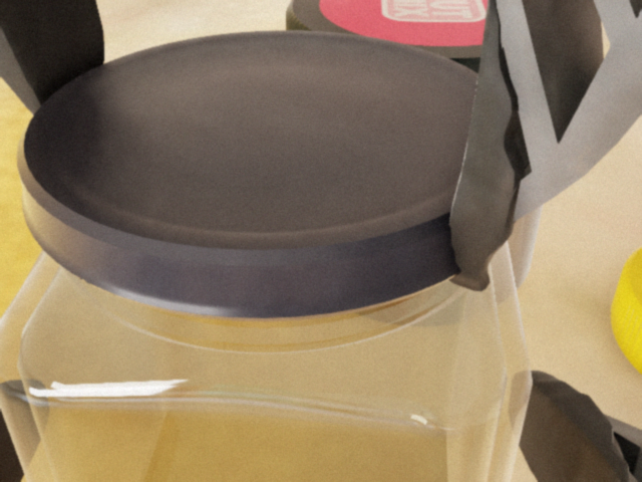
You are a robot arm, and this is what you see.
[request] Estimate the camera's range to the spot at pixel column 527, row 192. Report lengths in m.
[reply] 0.076 m.
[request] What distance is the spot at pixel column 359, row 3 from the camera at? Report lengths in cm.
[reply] 20.2 cm.
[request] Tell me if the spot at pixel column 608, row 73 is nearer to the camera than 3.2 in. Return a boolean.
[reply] True
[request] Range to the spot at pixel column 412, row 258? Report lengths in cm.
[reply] 8.3 cm.
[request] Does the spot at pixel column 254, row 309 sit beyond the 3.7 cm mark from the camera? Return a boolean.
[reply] True
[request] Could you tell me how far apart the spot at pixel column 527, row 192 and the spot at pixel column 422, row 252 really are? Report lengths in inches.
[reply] 0.5 in.
